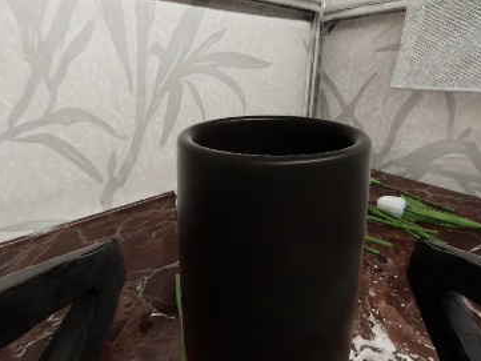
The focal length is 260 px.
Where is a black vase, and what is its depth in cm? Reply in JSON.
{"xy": [240, 283], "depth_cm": 8.0}
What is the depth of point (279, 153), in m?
0.13
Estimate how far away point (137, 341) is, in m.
0.25
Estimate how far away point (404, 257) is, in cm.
35.6
